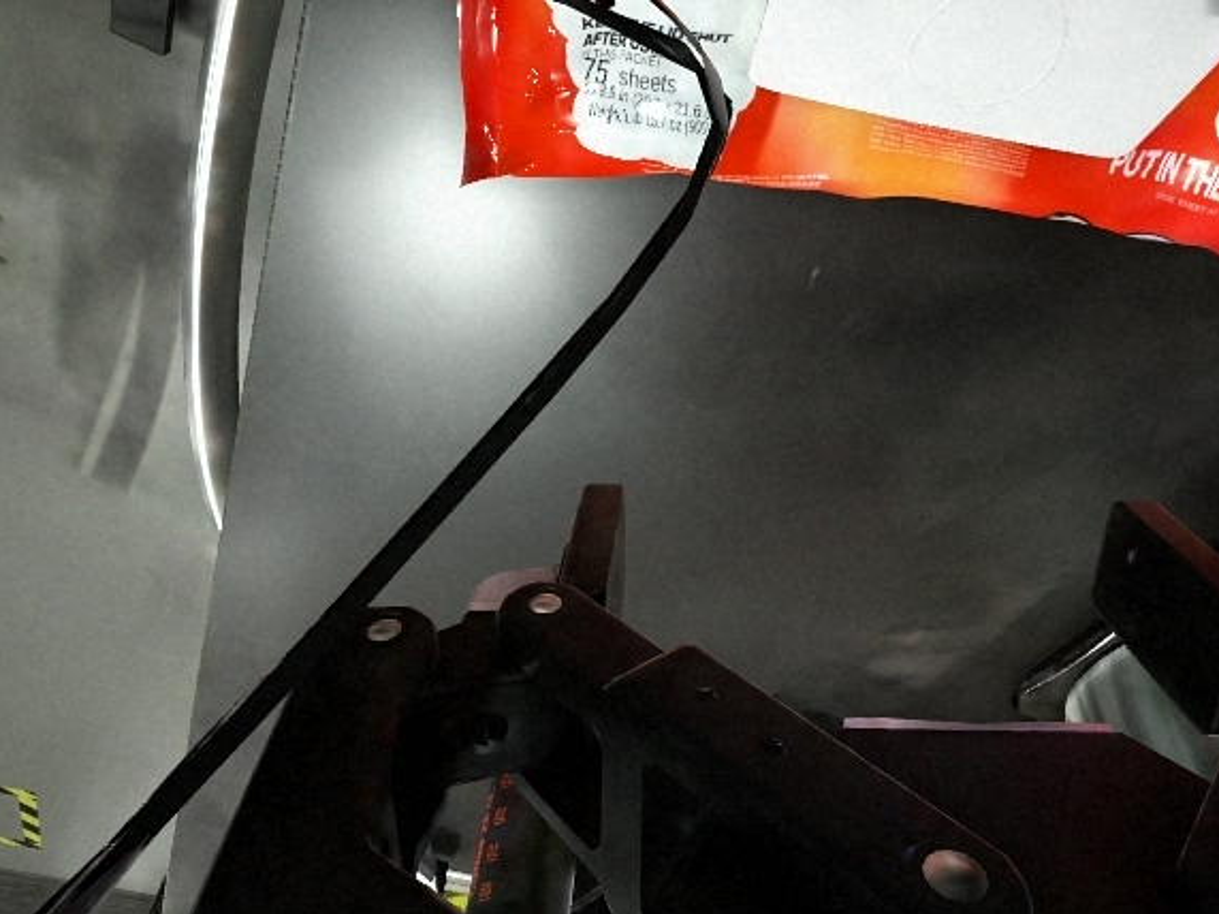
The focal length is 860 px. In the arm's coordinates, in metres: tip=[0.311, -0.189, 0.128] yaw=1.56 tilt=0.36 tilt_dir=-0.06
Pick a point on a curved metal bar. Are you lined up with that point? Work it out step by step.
Curved metal bar: pixel (227, 188)
Where the gripper would land: (800, 177)
Offset right in the image ≈ -0.245 m
Offset up in the image ≈ -0.069 m
Image right, in the arm's axes = (cos(yaw), sin(yaw)) = (cos(1.56), sin(1.56)) = (0.011, 1.000)
Image up, in the arm's axes = (-sin(yaw), cos(yaw)) = (-1.000, 0.011)
Move = offset right * image right + offset up * image up = -0.245 * (0.011, 1.000) + (-0.069) * (-1.000, 0.011) = (0.066, -0.246) m
New position = tip + move = (0.311, -0.189) + (0.066, -0.246) = (0.377, -0.435) m
Length of the move = sqrt(0.066^2 + (-0.246)^2) = 0.255 m
Lined up (within 0.02 m)? 0.255 >= 0.02, so no
